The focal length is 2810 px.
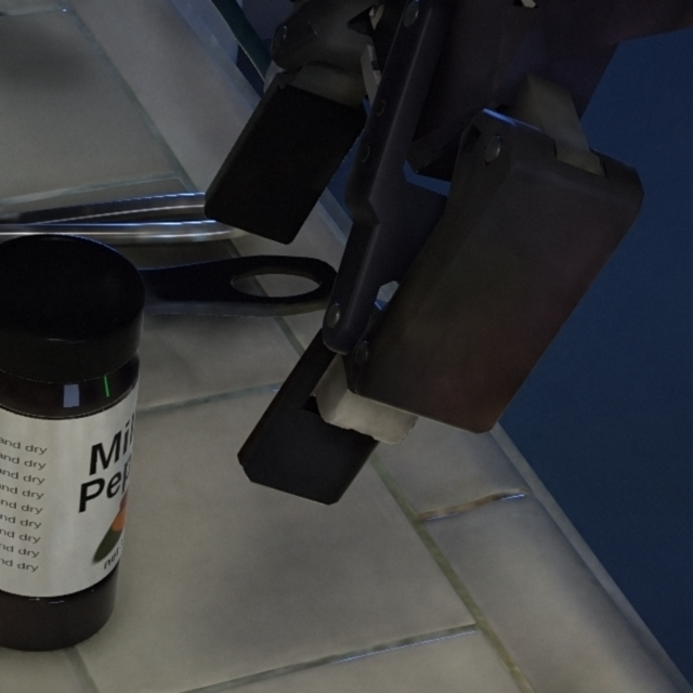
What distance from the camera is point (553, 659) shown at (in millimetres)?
769

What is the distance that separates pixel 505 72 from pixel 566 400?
73.19 inches

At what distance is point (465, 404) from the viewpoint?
1.655 ft

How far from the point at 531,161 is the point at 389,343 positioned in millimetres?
44

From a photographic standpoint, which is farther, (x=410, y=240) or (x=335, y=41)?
(x=335, y=41)

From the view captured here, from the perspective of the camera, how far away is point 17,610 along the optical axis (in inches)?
28.96

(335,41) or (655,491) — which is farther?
(655,491)

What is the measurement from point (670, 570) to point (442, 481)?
1399 mm

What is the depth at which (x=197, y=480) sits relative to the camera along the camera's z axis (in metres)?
0.810

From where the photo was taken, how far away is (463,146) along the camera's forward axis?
0.492 m

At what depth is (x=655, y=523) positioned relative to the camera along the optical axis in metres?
2.237

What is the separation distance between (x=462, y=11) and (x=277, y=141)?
9.2 centimetres

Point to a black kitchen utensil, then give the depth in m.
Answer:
[199, 283], 0.840 m

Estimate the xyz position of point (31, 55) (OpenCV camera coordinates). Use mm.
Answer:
(-109, -101, 974)

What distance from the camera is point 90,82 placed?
0.965 metres

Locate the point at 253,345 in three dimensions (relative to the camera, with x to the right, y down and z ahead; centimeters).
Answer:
(-2.8, 0.0, 86.1)

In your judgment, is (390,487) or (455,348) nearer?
(455,348)

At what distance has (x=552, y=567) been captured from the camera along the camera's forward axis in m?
0.795
